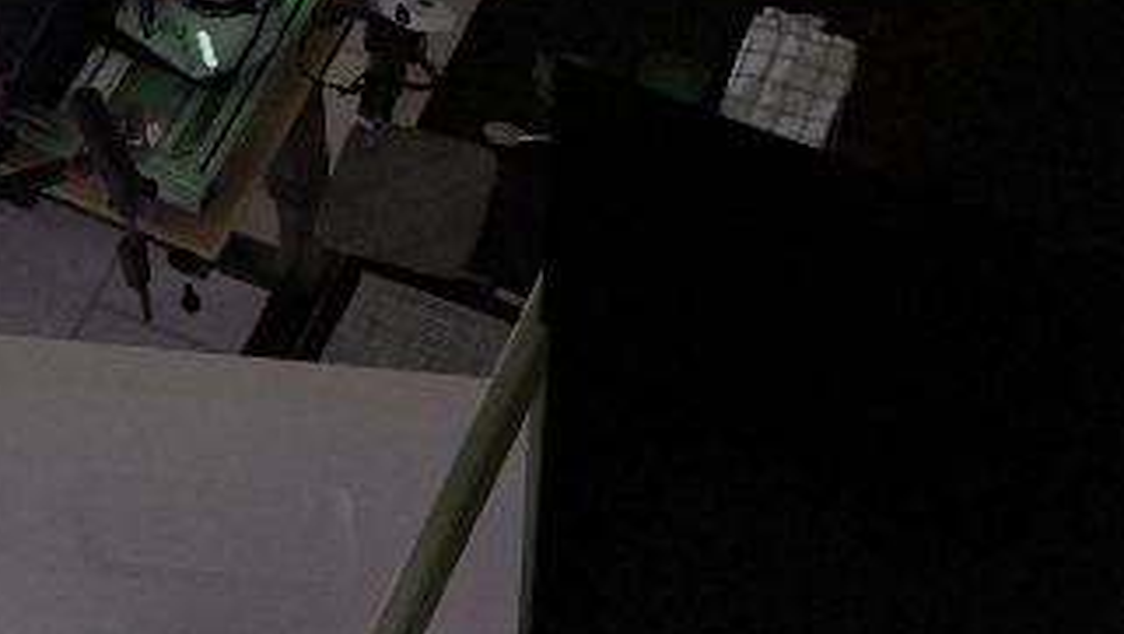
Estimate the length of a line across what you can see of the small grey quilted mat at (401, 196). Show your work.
Real span ≈ 20.8 cm
Edge pixels: (331, 178), (484, 217)
Span in the image = √((484 - 331)² + (217 - 178)²) = 158 px
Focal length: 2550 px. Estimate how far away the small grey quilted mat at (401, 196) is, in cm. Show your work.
Distance from the camera = focal length × real span / span in the image = 2550 × 20.8 / 158 = 335.7 cm
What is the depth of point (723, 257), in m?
1.507
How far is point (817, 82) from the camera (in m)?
3.372
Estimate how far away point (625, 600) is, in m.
2.002
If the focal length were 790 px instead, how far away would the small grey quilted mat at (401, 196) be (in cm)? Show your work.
Distance from the camera = focal length × real span / span in the image = 790 × 20.8 / 158 = 104.0 cm
